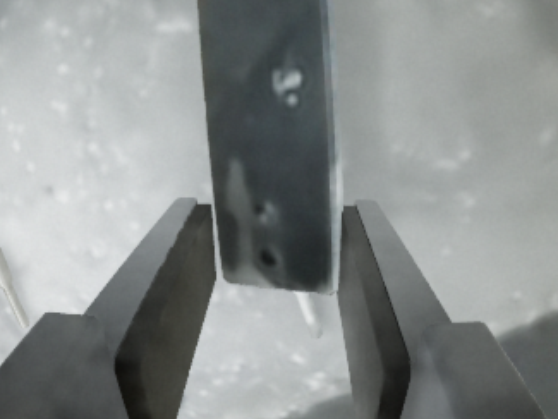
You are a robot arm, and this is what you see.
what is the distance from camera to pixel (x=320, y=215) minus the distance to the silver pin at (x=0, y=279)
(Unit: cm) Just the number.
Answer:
-4
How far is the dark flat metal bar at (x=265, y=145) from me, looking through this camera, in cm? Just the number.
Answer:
8
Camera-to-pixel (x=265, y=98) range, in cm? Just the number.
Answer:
8
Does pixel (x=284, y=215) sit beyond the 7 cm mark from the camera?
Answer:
yep
